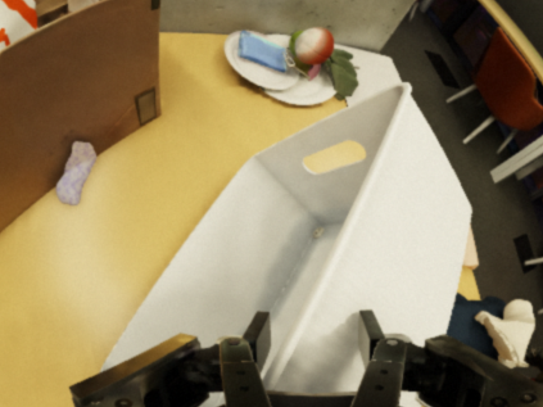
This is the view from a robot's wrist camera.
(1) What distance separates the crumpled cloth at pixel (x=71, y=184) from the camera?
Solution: approximately 16.0in
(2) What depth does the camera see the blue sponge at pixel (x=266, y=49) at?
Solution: approximately 23.5in
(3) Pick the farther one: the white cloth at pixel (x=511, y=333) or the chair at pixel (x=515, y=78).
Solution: the chair
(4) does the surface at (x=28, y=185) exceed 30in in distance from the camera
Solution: no
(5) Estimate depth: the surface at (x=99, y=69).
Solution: approximately 12.7in
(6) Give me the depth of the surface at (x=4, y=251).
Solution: approximately 14.1in
